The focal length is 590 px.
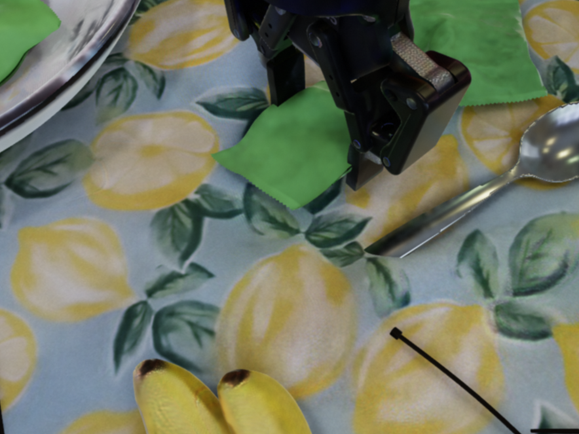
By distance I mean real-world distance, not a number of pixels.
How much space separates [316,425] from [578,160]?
21.1 cm

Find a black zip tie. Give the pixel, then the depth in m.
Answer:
[396,335], 0.291 m

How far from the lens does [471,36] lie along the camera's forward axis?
0.365 m

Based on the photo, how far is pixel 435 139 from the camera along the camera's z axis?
0.262 metres

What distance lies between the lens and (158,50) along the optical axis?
1.296 ft

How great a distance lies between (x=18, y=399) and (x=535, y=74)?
34.0cm

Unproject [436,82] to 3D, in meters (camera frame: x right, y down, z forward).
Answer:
(0.056, -0.051, 0.221)

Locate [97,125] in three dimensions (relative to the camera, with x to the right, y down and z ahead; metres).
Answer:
(-0.117, -0.056, 0.361)

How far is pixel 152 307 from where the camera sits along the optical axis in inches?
11.67

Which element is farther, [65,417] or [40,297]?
[40,297]

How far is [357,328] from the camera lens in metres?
0.292

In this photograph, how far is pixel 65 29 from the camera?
1.244 feet

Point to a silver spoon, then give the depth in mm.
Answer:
(545,152), 340 mm

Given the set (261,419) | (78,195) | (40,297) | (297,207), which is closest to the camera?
(261,419)

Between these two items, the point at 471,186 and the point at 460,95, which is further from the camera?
the point at 471,186

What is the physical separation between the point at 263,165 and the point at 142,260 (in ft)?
0.270

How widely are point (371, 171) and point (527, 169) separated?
0.091 m

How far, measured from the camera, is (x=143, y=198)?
340 millimetres

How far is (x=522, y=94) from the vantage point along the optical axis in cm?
35.6
